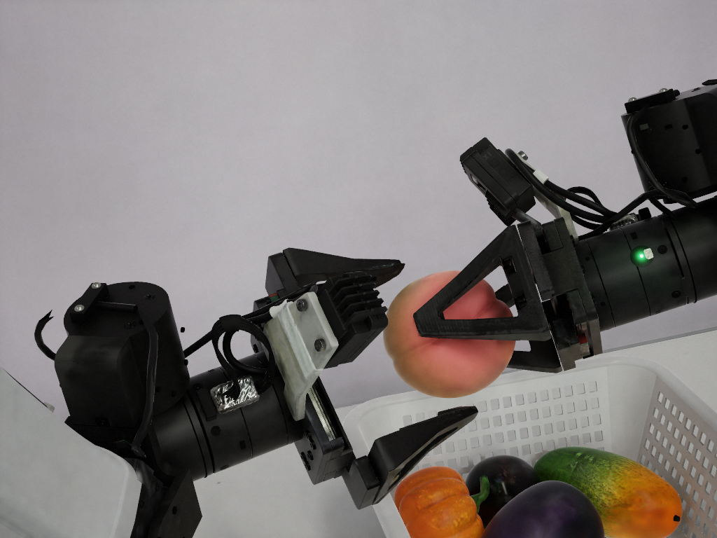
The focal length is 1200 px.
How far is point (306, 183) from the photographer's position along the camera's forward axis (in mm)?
1108

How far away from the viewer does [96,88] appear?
40.42 inches

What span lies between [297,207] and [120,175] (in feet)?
0.54

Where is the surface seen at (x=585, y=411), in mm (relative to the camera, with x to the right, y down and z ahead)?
(183, 115, 967)

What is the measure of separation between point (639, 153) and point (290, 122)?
46.5cm

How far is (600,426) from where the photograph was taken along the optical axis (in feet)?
3.19

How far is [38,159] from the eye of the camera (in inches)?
40.65

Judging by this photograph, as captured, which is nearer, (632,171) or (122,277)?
(122,277)

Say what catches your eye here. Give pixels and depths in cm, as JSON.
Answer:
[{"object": "white plastic basket", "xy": [630, 410], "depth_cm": 96.8}]

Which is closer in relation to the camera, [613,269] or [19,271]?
[613,269]

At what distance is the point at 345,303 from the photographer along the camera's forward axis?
0.62m

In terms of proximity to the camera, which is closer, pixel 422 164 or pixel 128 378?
pixel 128 378

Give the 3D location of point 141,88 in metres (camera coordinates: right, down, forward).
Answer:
(-0.187, -0.156, 1.037)

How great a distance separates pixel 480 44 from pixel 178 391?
0.58 metres

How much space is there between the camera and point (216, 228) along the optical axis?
1097 millimetres

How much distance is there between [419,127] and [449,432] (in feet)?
1.53

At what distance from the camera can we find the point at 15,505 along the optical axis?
0.51m

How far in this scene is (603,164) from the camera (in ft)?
3.91
